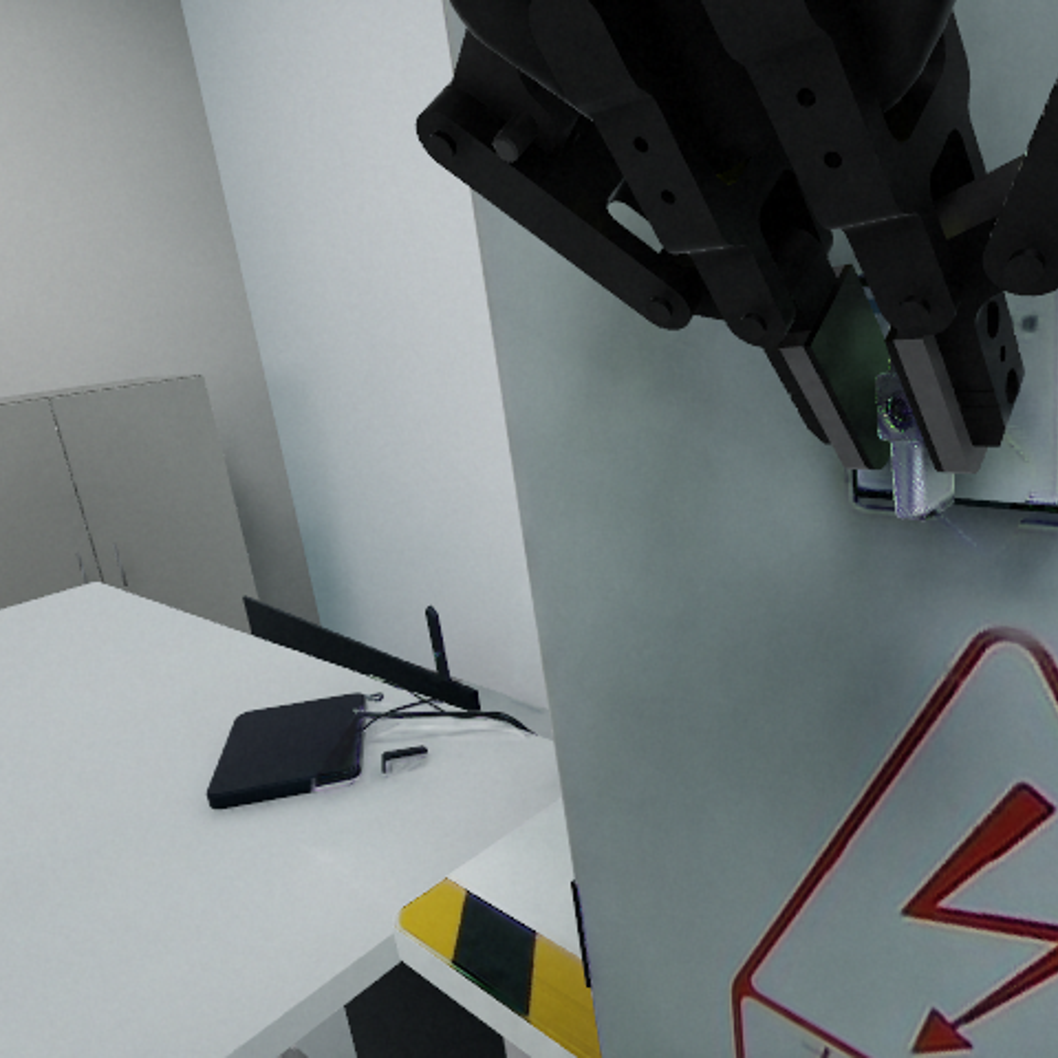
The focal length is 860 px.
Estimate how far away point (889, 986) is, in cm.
25.2
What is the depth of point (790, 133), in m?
0.113
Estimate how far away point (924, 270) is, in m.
0.128
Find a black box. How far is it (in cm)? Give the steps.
Location: (267, 770)
Edges: (218, 763), (365, 736)
Apparent size = √((365 - 218)² + (763 - 736)²) = 149 px
Real size ≈ 13.3 cm
Depth = focal length × real size / apparent size = 860 × 13.3 / 149 = 76.8 cm
